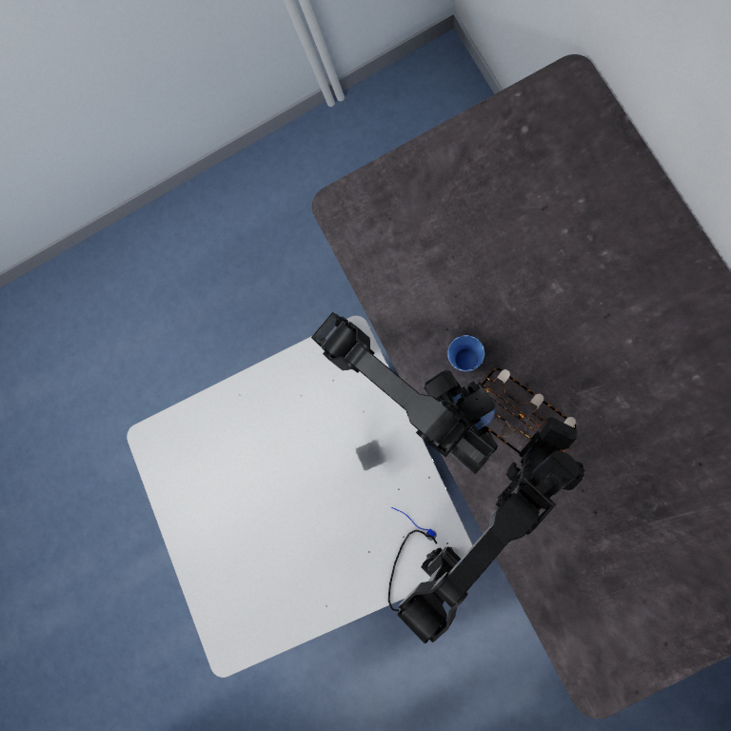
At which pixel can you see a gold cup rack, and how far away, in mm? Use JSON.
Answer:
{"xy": [502, 377], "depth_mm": 1314}

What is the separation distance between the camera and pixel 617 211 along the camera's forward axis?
1.464 meters

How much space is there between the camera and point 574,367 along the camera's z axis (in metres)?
1.433

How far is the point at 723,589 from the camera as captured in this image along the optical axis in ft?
4.315

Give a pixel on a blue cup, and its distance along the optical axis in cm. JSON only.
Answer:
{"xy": [465, 353], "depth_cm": 147.9}

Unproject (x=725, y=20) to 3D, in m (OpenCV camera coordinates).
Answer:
(0.622, -0.596, 1.039)

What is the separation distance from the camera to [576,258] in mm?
1467

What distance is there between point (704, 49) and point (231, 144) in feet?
5.950

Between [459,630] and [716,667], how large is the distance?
83.3 centimetres

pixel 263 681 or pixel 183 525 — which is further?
pixel 263 681

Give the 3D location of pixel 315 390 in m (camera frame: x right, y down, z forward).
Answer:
(-0.128, 0.065, 1.542)

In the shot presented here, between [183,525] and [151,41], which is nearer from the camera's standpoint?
[183,525]

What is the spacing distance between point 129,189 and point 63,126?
46.1cm

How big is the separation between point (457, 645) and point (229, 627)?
3.161ft

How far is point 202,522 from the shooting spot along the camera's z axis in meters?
1.548

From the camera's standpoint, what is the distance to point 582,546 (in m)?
1.377

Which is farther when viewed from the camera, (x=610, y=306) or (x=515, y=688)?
(x=515, y=688)

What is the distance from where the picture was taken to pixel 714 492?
1.344m

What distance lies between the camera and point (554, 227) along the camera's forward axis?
148.6cm
